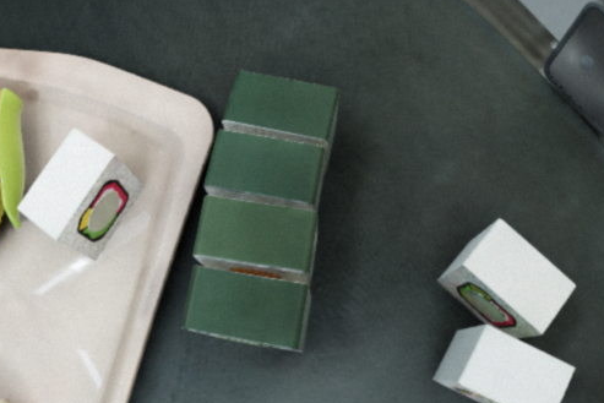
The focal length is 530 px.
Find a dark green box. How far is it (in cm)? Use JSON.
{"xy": [246, 310], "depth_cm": 15.6}
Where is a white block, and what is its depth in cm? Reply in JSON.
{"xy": [527, 369], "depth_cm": 14.9}
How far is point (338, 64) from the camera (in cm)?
23.2
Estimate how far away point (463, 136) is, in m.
0.22
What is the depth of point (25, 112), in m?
0.22
